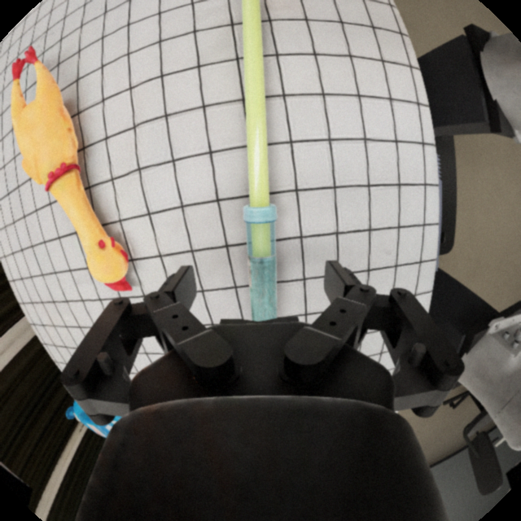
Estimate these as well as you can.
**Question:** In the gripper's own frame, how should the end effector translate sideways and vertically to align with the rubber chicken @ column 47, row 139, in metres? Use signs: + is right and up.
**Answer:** -0.207, 0.123

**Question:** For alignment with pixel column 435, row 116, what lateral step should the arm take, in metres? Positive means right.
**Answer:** 0.307

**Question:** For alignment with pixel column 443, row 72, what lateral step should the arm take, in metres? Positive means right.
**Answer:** 0.294

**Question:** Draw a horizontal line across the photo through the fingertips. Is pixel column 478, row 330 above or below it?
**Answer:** below

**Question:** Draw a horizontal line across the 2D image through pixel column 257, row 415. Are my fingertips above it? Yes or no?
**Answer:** yes

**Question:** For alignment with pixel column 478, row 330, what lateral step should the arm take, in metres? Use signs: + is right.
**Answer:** 0.395

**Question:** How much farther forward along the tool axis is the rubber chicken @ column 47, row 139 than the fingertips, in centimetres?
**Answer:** 3.2

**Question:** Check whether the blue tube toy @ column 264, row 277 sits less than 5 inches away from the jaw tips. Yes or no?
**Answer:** yes

